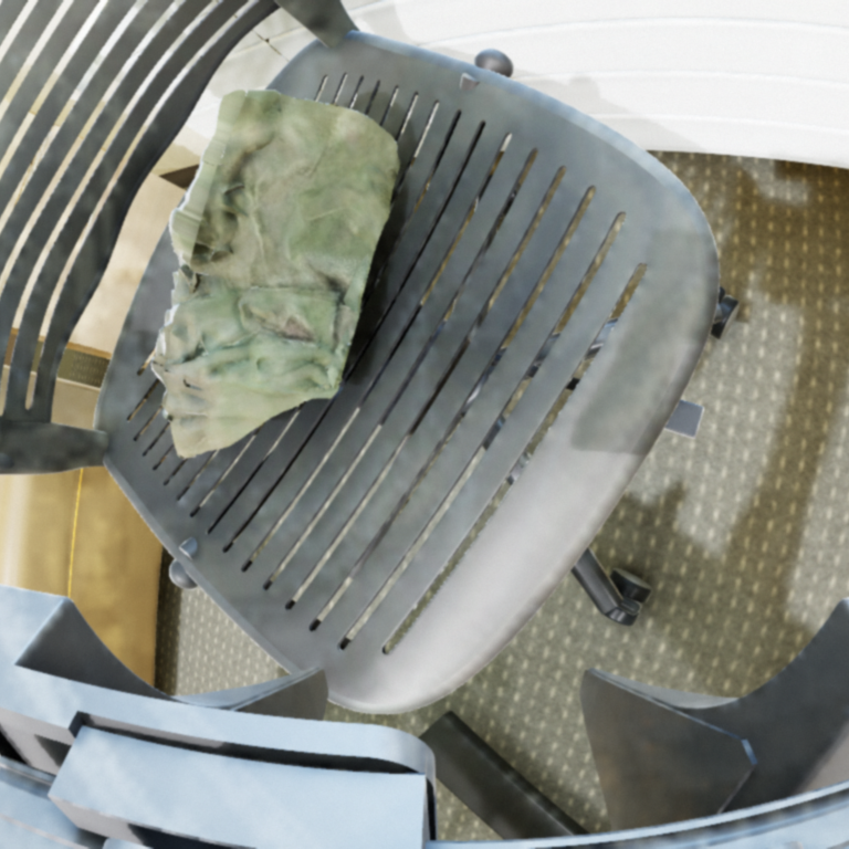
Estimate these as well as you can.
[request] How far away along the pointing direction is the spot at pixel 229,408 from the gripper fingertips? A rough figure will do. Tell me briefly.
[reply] Roughly 22 centimetres.
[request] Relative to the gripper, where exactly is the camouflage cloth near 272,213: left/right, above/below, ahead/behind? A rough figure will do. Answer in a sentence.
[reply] It needs 12 centimetres to the left, 11 centimetres up and 26 centimetres forward.
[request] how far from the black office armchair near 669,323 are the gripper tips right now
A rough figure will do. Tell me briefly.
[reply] Looks like 21 centimetres.
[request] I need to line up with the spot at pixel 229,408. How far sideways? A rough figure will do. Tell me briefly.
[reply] Probably 15 centimetres to the left.
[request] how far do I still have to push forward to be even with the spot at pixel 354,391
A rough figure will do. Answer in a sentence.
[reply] The spot at pixel 354,391 is 26 centimetres ahead.
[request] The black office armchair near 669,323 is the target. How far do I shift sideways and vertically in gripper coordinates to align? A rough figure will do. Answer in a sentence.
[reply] In the gripper's own frame, pointing the fingers straight at the black office armchair near 669,323 calls for a shift of 11 centimetres to the right and 6 centimetres up.
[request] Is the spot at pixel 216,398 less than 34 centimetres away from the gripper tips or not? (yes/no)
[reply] Yes
